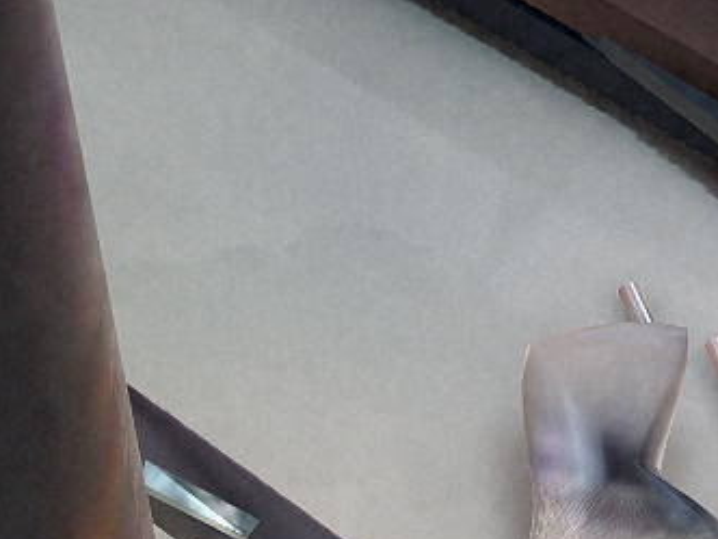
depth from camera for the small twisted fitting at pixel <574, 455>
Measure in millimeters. 853
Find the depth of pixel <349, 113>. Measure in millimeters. 974
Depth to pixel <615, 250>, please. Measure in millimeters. 953
